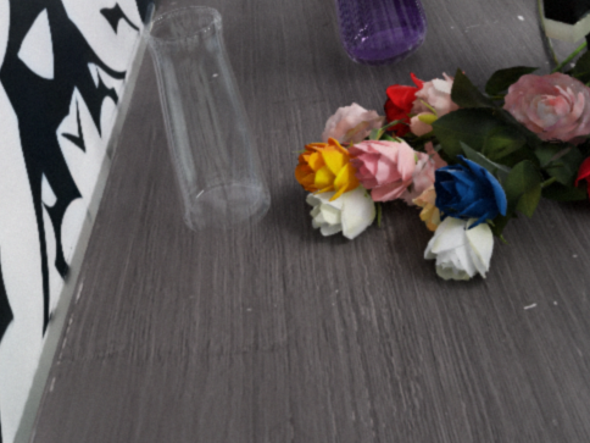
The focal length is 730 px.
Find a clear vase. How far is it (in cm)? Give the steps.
Location: (226, 172)
Edges: (177, 8), (233, 232)
Size in pixels = √((233 - 177)² + (232 - 8)²) = 231 px
Actual size ≈ 20.8 cm
Depth = focal length × actual size / size in pixels = 730 × 20.8 / 231 = 65.7 cm
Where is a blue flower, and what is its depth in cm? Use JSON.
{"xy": [502, 183], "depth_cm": 58.4}
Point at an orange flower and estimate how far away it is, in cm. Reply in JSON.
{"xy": [334, 175], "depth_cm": 64.9}
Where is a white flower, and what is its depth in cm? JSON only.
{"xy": [449, 254], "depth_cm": 57.3}
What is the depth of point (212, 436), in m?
0.510
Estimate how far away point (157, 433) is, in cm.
52.2
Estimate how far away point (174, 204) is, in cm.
74.6
